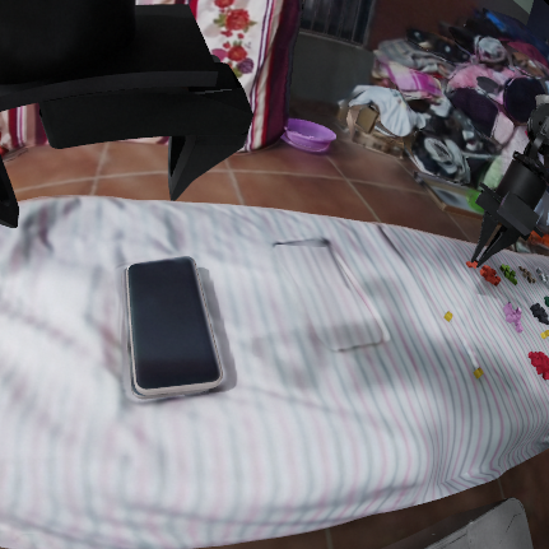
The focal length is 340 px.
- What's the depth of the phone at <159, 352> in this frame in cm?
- Roughly 27.2cm.
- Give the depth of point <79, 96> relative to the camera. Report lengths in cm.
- Roughly 8.2cm.
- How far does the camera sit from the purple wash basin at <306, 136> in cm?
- Roughly 180.2cm.
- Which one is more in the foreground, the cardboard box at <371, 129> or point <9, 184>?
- Point <9, 184>.
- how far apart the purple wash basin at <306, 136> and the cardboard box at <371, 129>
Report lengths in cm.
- Roughly 57.5cm.
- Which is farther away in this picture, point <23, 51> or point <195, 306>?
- Point <195, 306>.
